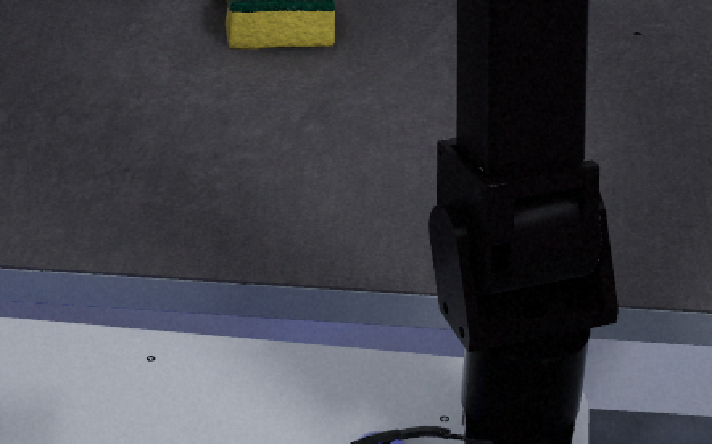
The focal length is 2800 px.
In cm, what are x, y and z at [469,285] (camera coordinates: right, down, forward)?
(5.5, 3.1, 134.7)

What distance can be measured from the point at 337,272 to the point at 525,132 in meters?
0.237

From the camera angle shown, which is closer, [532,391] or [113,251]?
[532,391]

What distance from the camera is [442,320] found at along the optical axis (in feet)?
5.026

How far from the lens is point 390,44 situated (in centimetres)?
171.6

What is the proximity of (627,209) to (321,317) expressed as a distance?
191 millimetres

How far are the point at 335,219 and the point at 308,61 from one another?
6.28 inches

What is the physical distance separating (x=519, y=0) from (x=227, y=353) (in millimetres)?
297

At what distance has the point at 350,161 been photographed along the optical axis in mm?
1615

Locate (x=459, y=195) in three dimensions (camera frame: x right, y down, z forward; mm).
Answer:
(50, -13, 1355)

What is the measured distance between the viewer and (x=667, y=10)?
69.33 inches

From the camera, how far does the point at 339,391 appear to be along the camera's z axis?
146.7cm

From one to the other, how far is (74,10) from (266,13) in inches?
4.94

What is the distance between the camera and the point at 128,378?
4.812 feet

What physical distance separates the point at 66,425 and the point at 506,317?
0.778ft

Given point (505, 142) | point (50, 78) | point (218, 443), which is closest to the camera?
point (505, 142)

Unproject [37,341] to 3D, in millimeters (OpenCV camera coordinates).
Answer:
(-169, 64, 1487)

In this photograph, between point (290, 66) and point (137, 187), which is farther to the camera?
point (290, 66)

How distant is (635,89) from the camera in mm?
1688

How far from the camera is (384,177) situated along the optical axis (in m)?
1.604

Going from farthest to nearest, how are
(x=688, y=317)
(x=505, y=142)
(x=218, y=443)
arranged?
1. (x=688, y=317)
2. (x=218, y=443)
3. (x=505, y=142)

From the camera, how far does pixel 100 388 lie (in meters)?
1.459

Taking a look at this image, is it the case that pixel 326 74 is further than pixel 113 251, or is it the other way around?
pixel 326 74
